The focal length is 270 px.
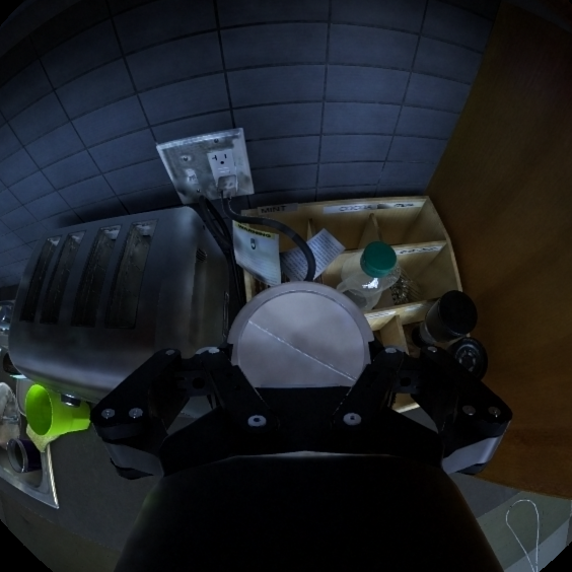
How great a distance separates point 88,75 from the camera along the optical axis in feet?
0.52

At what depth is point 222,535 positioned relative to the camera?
21 mm

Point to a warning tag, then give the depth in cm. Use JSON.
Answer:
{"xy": [260, 247], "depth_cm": 26.3}

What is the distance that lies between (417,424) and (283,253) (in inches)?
9.70

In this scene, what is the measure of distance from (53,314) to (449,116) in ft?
1.91

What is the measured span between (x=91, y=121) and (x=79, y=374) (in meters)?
0.29

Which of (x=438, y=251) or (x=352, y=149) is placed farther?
(x=438, y=251)

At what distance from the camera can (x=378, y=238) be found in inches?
14.70

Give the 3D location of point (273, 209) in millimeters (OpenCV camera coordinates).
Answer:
(-18, -107, 360)

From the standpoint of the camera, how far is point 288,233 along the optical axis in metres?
0.25

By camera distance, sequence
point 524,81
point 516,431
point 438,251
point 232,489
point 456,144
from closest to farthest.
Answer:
1. point 232,489
2. point 524,81
3. point 516,431
4. point 456,144
5. point 438,251

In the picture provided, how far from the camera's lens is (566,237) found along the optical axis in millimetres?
141

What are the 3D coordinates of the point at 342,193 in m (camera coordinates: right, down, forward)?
(0.087, -0.144, 0.389)

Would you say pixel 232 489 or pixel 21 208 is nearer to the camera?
pixel 232 489

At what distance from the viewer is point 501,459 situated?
8.64 inches

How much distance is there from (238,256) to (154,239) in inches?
3.84

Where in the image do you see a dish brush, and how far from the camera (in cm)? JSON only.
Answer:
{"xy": [7, 326], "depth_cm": 27.3}

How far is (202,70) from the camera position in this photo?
0.19m

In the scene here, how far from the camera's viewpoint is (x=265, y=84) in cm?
22.0

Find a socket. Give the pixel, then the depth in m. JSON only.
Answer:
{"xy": [204, 156], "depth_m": 0.290}
